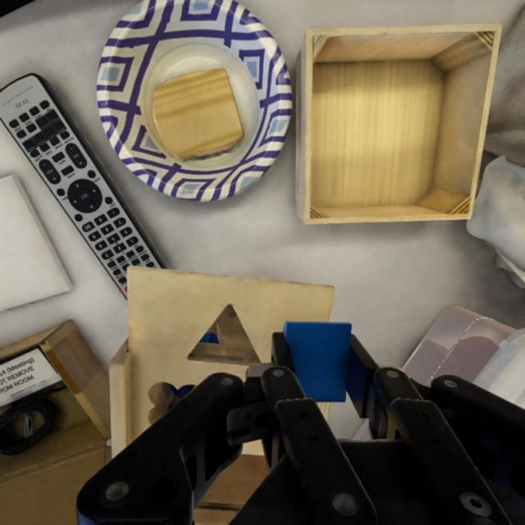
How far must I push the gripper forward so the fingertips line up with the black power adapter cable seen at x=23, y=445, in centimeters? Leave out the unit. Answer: 17.9
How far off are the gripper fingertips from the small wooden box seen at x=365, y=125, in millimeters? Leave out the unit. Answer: 219
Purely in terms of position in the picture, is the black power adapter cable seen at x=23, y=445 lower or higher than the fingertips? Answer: lower
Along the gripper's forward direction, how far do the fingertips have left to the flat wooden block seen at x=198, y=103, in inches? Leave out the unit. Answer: 6.0
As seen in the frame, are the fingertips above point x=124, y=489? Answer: yes
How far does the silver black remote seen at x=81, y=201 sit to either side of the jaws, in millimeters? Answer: left by 178
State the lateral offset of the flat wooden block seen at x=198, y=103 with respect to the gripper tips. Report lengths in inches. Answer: left by 2.9
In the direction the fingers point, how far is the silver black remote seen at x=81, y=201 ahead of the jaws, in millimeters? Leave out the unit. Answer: 148
